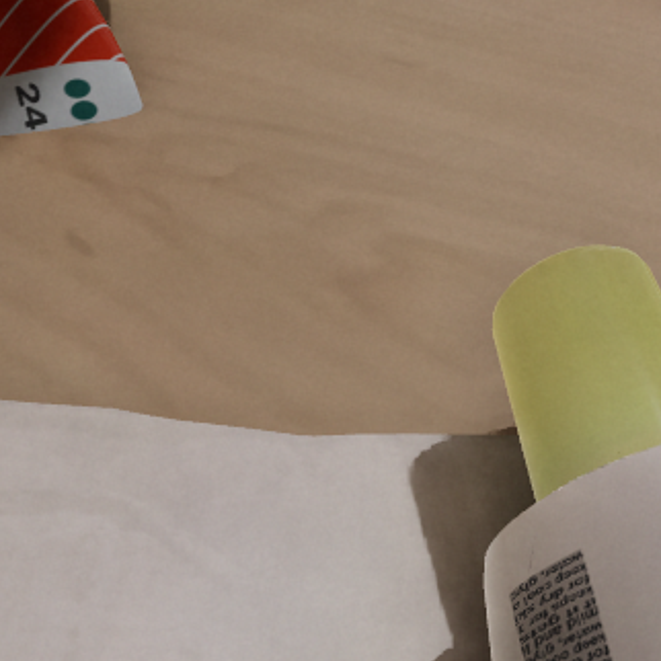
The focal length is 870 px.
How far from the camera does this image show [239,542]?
112 mm

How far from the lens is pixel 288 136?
0.17m

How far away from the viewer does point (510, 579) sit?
3.19 inches

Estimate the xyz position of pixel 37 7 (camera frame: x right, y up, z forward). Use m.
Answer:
(-0.063, 0.071, 0.193)

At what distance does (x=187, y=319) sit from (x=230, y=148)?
0.05 meters

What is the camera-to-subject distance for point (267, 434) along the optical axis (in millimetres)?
121

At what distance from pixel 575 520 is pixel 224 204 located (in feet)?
0.33

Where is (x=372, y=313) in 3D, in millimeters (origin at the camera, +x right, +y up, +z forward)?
(7, 3, 139)

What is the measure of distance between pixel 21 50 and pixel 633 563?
0.17 m

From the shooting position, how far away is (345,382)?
130mm

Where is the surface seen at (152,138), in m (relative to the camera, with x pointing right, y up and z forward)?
(-0.035, 0.039, 0.177)

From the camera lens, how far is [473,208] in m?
0.16

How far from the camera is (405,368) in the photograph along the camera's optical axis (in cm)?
13.1

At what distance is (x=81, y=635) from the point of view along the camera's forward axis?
10.7 centimetres

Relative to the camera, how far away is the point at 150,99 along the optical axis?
0.616 feet
